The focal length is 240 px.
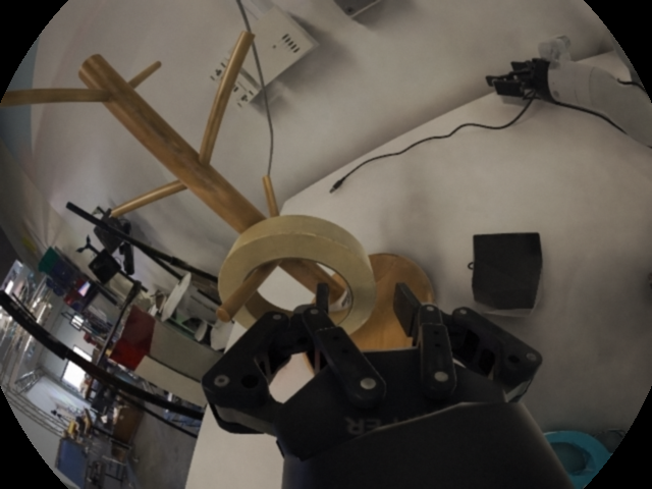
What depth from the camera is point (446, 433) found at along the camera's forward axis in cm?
3.0

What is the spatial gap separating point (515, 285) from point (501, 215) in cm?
12.6

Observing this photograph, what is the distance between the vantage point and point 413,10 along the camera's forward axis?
0.968 ft

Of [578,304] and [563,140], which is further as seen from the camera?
[563,140]

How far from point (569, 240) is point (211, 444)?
512 mm

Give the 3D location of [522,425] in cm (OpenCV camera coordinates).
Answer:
(3.8, 3.5, 2.7)

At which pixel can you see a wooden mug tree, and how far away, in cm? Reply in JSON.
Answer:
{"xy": [132, 114], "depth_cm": 10.7}

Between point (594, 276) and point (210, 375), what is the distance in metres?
0.264

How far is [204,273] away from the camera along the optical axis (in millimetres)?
825

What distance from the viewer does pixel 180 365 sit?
0.772 m

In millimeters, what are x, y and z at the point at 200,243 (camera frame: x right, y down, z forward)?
(-514, -2, 911)

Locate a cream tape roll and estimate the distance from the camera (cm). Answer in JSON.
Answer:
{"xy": [243, 254], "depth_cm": 14.8}

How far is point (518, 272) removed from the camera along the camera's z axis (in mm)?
128

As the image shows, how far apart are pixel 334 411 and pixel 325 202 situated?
471 mm

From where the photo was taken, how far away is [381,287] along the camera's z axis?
0.253 meters

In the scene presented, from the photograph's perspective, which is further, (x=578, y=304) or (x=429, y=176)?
(x=429, y=176)

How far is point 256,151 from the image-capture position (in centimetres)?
58.7

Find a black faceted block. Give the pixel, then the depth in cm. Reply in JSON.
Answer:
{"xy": [506, 286], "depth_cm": 13.1}

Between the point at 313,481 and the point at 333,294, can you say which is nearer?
the point at 313,481

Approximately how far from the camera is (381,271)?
26.8 centimetres
